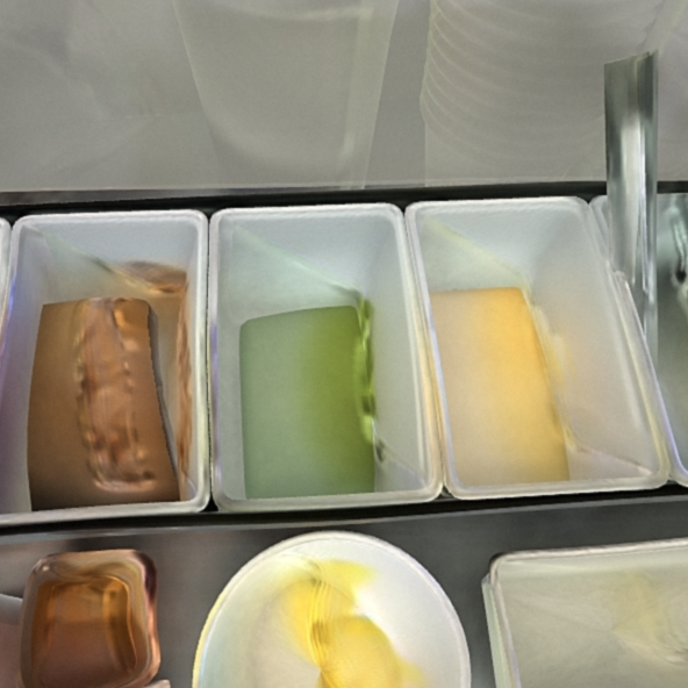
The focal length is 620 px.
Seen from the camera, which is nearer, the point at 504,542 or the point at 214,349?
the point at 214,349

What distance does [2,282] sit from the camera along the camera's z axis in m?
0.265

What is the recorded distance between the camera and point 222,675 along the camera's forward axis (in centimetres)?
25.7

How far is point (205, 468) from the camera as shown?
0.240 meters

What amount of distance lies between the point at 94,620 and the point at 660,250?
31.6 centimetres

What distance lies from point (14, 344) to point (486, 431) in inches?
8.67

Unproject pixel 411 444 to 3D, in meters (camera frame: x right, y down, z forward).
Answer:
(0.029, 0.043, 0.268)

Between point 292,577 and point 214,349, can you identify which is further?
point 292,577

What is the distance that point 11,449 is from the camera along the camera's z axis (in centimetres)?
25.4

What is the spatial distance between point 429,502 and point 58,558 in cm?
16.3

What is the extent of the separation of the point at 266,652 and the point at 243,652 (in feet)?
0.044

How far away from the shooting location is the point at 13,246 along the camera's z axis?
272 millimetres

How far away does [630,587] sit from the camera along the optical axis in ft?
1.036

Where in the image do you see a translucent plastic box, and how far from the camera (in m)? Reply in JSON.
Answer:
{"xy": [678, 656], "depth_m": 0.304}

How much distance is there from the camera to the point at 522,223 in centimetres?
30.9

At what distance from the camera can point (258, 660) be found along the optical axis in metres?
0.284

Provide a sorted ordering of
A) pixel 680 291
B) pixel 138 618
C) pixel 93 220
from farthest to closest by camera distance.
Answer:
pixel 680 291 > pixel 93 220 > pixel 138 618

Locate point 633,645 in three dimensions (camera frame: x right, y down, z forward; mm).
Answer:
(141, 147, 304)
